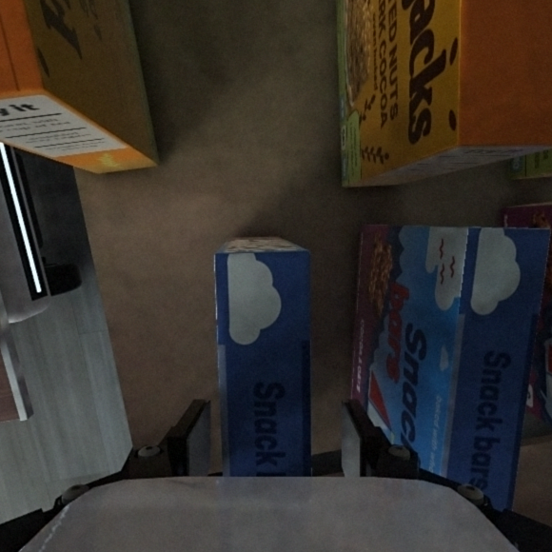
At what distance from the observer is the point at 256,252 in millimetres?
138

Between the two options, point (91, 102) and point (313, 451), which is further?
point (313, 451)

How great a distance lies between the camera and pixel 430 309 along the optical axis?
16.9 cm

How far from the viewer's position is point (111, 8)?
0.643 ft

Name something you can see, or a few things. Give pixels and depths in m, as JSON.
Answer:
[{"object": "blue box", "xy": [259, 439], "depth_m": 0.148}]

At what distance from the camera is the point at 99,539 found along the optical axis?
0.224 feet

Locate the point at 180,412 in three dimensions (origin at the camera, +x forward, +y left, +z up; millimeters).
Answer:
(288, 76, -108)

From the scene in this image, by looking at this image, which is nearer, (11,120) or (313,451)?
(11,120)

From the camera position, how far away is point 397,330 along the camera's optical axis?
205 mm

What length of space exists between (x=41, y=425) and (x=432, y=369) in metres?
1.195

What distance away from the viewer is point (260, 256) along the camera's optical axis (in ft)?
0.452

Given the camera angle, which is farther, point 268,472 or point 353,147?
point 353,147

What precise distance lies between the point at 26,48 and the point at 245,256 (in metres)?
0.092

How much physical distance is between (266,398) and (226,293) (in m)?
0.046

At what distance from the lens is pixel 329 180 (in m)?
0.271

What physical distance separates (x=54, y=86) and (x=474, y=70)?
138 millimetres

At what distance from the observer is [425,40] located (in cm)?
13.7

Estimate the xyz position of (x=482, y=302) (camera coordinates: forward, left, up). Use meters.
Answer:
(0.148, -0.086, -0.011)
